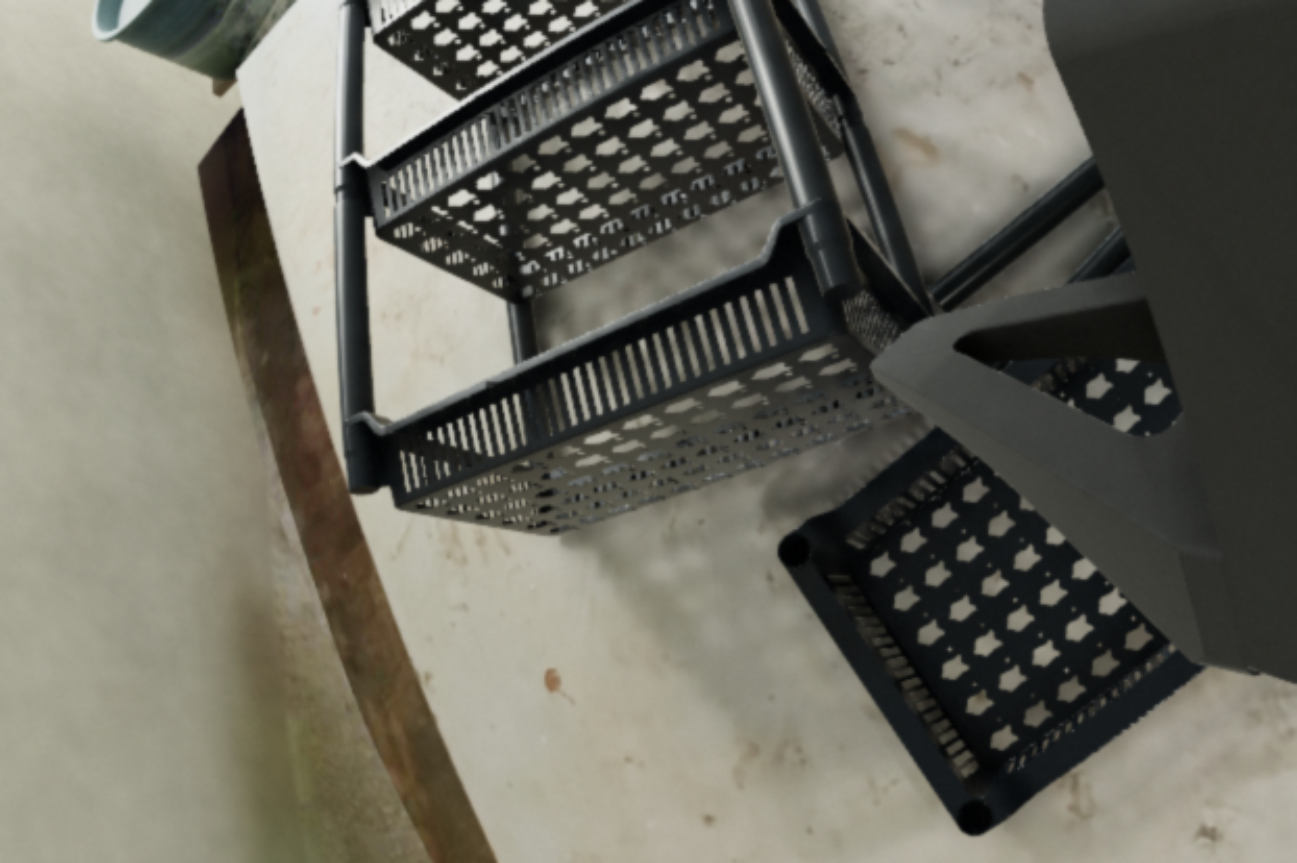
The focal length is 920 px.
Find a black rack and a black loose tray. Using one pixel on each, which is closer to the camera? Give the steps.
Black rack: at (816, 244), depth ≈ 31.8 cm
Black loose tray: at (1008, 791), depth ≈ 35.7 cm
Comparison: 31.8 < 35.7
Closer to the camera: black rack
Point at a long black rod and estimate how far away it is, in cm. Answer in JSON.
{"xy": [995, 253], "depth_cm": 43.9}
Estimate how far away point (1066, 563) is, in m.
0.405
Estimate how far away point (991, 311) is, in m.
0.140
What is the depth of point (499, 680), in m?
0.541
